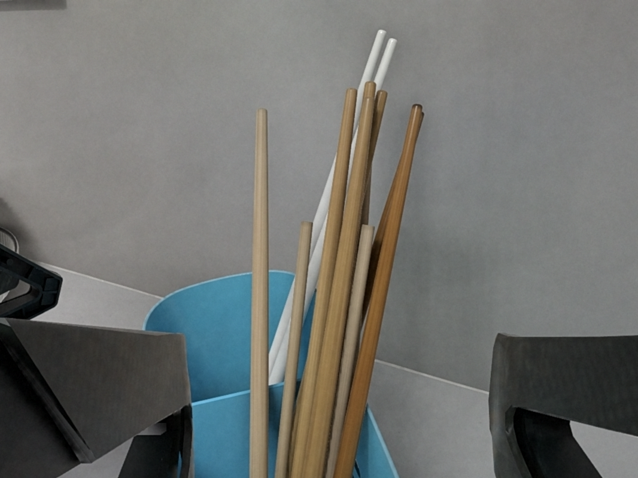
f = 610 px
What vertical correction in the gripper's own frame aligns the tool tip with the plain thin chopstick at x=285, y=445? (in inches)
The gripper should go 3.5in down.
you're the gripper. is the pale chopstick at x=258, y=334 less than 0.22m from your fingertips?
yes
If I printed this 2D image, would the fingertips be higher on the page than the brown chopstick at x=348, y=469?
Yes.
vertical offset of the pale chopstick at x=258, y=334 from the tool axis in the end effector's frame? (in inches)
Shift 1.9in down.
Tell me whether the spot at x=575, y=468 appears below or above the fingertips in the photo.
The spot at x=575, y=468 appears below the fingertips in the photo.
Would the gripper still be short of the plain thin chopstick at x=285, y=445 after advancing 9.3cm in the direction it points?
yes
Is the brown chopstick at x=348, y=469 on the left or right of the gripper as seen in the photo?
Right, judging by the image.
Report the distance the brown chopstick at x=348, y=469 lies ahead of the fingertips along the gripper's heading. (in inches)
Still 4.8in.
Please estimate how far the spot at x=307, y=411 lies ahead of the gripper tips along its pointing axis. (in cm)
Still 13.3cm.
